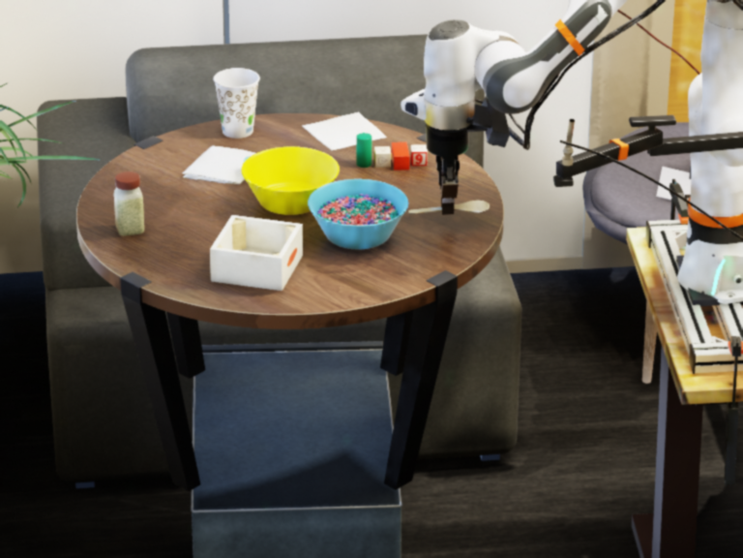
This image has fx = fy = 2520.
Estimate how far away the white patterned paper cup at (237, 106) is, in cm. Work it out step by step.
Physical size ~ 13.6 cm
Opposite edges: (237, 67), (237, 138)
Size in pixels = 138 - 67 = 71 px
Depth = focal length * physical size / size in pixels = 2520 * 13.6 / 71 = 482.7 cm
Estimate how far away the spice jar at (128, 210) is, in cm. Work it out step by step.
Physical size ~ 11.4 cm
Opposite edges: (126, 171), (130, 235)
Size in pixels = sqrt((130 - 126)**2 + (235 - 171)**2) = 64 px
Depth = focal length * physical size / size in pixels = 2520 * 11.4 / 64 = 448.9 cm
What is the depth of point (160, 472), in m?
5.42
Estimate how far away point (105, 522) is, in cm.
534.6
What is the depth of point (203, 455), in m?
4.70
